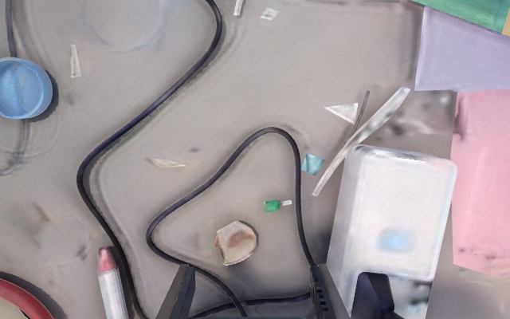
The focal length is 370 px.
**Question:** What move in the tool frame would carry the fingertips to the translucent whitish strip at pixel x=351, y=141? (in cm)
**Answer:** Move the gripper 5.7 centimeters right, 5.2 centimeters up and 6.0 centimeters forward.

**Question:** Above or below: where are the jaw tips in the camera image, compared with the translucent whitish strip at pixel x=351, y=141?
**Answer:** The jaw tips appear below the translucent whitish strip at pixel x=351, y=141 in the camera image.

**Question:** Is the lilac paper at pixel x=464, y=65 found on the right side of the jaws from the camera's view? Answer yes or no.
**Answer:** yes

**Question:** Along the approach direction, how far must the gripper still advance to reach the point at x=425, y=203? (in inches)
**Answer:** That'd be 1.3 inches.

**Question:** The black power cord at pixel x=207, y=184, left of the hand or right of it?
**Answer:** Easy: left.

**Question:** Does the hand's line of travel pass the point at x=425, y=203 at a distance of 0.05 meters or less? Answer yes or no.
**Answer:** no

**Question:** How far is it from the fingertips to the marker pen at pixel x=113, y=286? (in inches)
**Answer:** The marker pen at pixel x=113, y=286 is 3.8 inches away.

